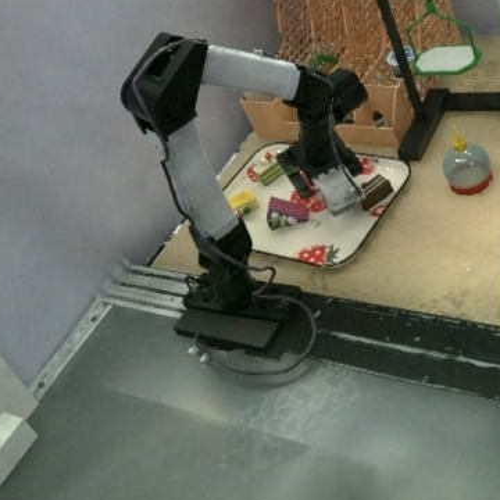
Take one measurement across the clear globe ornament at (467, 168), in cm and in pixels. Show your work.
Real size: about 9.7 cm
Endpoints: (454, 141), (479, 192)
Size in the image = sqrt((479 - 454)^2 + (192 - 141)^2) = 57 px
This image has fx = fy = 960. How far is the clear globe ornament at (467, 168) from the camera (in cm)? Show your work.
Distance from the camera = focal length * real size / size in the image = 960 * 9.7 / 57 = 163.4 cm
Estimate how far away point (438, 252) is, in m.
1.492
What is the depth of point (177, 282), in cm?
162.8
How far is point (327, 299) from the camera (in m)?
1.482
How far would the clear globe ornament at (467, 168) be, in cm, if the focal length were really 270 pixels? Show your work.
Distance from the camera = focal length * real size / size in the image = 270 * 9.7 / 57 = 45.9 cm
